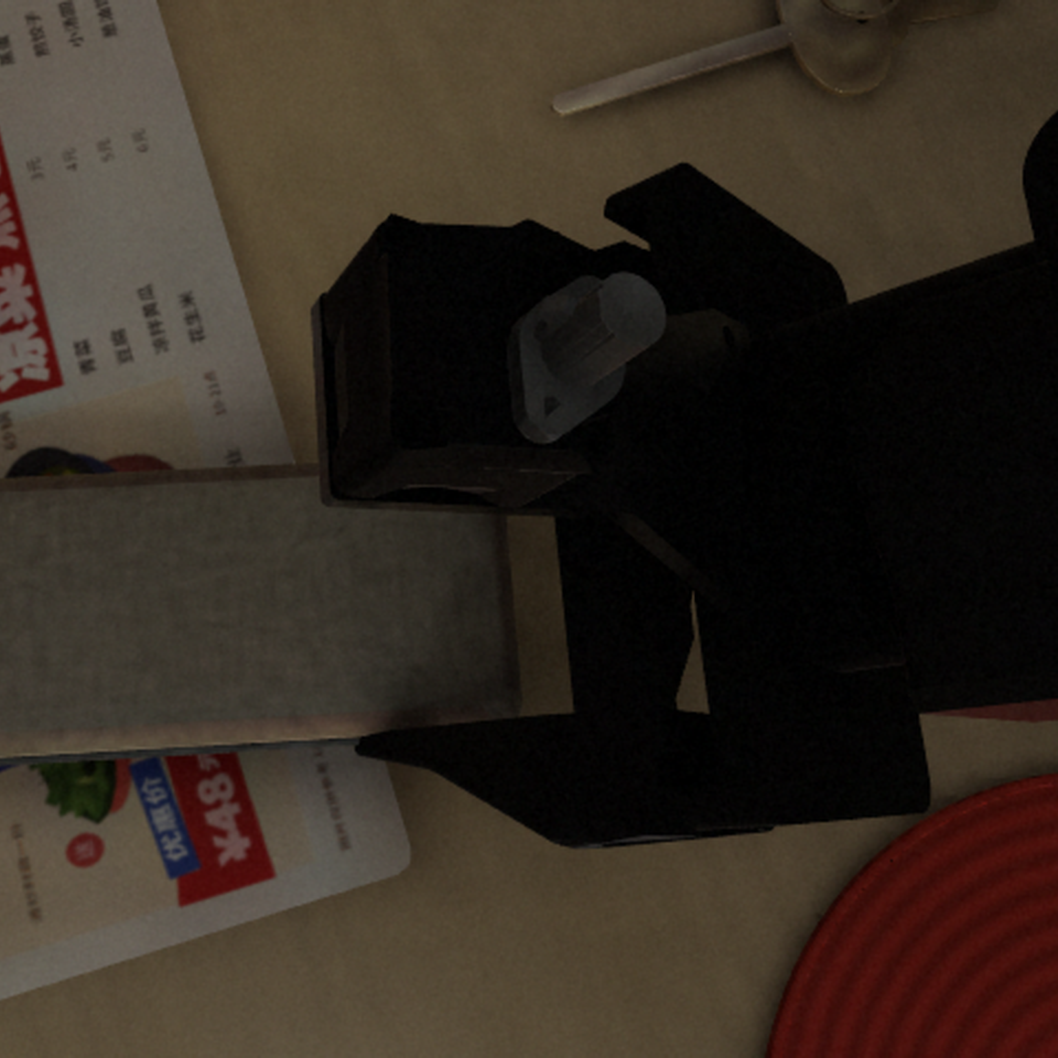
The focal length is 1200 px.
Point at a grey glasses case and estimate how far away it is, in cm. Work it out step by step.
Location: (371, 629)
Endpoints: (103, 474), (117, 758)
Size in the image = √((117 − 103)² + (758 − 474)²) = 284 px
True size ≈ 5.9 cm
Depth = focal length × true size / size in the image = 1200 × 5.9 / 284 = 24.9 cm
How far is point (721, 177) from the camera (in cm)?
32.8
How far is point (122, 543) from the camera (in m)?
0.249
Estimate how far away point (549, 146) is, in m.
0.330
